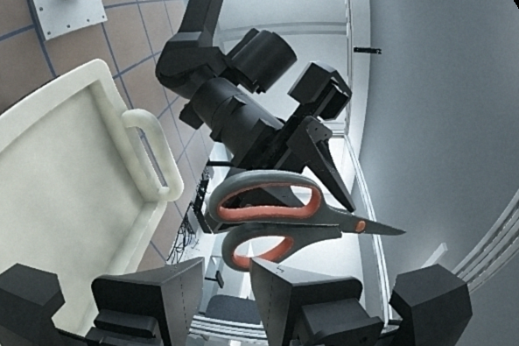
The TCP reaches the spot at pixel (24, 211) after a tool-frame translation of 19 centimetres left, 2 centimetres up and 2 centimetres forward.
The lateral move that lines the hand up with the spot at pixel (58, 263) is 18 centimetres left.
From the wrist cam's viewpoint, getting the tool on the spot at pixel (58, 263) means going down.
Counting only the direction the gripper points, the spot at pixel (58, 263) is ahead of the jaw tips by 4 centimetres.
